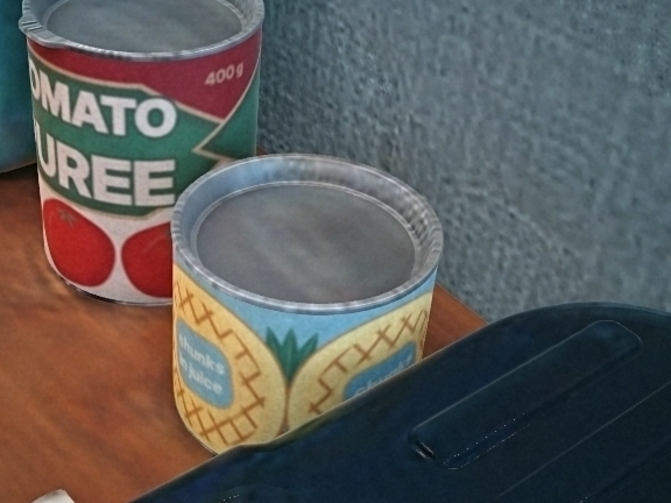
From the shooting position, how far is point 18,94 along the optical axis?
0.336 metres

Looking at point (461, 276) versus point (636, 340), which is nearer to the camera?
point (636, 340)

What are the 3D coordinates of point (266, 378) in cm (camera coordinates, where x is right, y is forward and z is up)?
(-1.6, 25.8, -3.0)

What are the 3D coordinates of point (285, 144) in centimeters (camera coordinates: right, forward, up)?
(-1.9, 41.2, 4.0)

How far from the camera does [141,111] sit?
0.288 m

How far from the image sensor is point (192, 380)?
0.274m

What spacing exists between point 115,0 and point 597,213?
150 mm

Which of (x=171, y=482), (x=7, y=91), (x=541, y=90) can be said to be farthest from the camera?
(x=7, y=91)

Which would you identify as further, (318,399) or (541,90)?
(541,90)

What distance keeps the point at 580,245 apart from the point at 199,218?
0.355 feet

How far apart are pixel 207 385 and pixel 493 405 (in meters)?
0.071

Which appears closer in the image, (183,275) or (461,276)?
(183,275)

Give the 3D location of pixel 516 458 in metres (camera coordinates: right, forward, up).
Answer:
(0.038, 0.231, -0.043)

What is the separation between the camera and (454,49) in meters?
0.326

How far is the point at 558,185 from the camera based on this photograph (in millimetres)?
312

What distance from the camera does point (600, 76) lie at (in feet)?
0.944

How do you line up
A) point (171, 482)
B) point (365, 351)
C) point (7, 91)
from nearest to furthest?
point (171, 482)
point (365, 351)
point (7, 91)

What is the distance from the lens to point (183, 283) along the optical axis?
0.859ft

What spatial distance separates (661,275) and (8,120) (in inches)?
7.82

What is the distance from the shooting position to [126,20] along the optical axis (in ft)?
1.015

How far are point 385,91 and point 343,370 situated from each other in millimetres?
129

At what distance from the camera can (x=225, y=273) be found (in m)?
0.262

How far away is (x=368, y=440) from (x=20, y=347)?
12.3 cm
